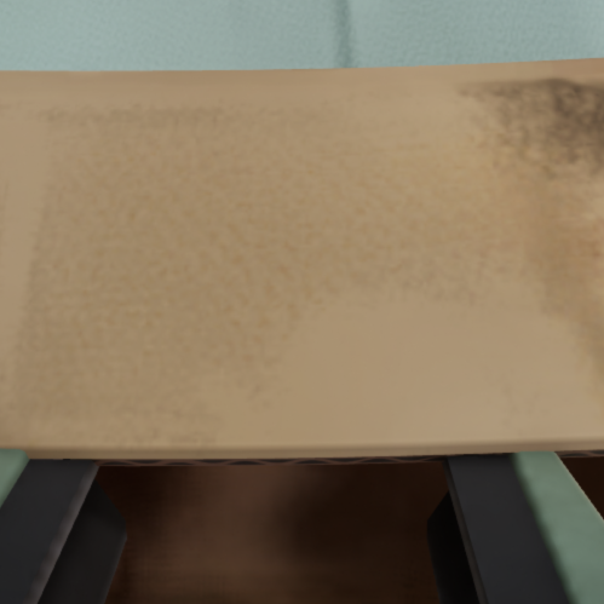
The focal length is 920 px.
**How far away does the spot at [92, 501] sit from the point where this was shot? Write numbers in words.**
five inches

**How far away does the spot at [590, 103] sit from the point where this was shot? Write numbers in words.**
five inches

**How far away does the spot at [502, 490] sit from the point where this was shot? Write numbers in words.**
four inches

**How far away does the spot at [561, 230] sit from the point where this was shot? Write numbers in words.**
five inches

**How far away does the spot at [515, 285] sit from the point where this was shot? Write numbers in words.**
five inches

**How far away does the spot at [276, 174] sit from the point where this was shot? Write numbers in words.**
five inches

